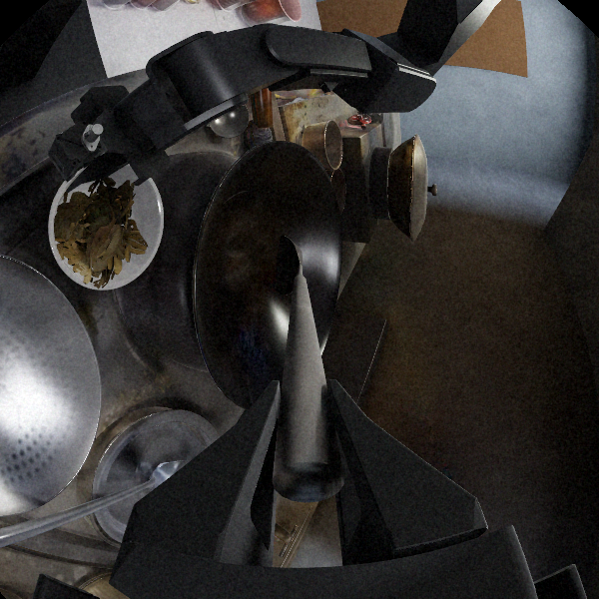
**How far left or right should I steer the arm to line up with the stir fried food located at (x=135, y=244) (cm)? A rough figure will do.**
That's 20 centimetres to the left.

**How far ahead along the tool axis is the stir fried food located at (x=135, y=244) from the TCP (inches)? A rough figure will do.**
That'd be 8 inches.

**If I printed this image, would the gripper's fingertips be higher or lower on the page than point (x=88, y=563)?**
In the image, the gripper's fingertips appear higher than point (x=88, y=563).

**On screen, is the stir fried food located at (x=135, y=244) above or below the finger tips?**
In the camera image, the stir fried food located at (x=135, y=244) is above the finger tips.

